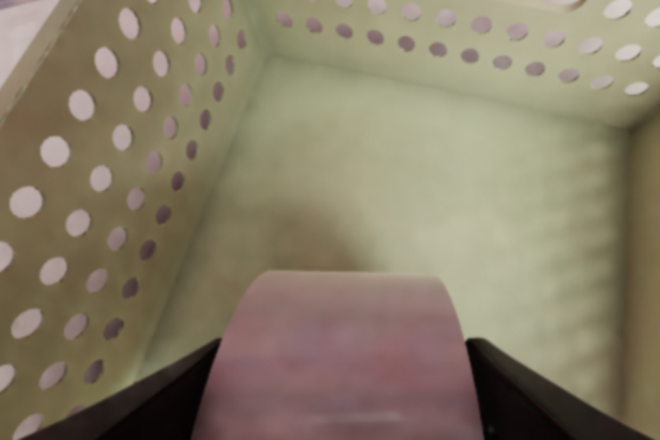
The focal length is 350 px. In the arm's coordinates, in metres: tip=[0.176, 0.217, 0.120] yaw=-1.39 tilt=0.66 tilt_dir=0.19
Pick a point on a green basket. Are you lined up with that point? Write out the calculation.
Green basket: at (528, 178)
Spot straight below the gripper: (354, 355)
Error right in the image ≈ 0.081 m
Error up in the image ≈ 0.079 m
Image right, in the arm's axes = (cos(yaw), sin(yaw)) = (cos(-1.39), sin(-1.39)) = (0.180, -0.984)
Image up, in the arm's axes = (-sin(yaw), cos(yaw)) = (0.984, 0.180)
Move = error right × image right + error up × image up = 0.081 × (0.180, -0.984) + 0.079 × (0.984, 0.180) = (0.092, -0.065) m
Goal = tip + move = (0.176, 0.217) + (0.092, -0.065) = (0.268, 0.152) m
Length of the move = √(0.092² + (-0.065)²) = 0.113 m
Lined up (within 0.02 m)? 0.113 ≥ 0.02, so no
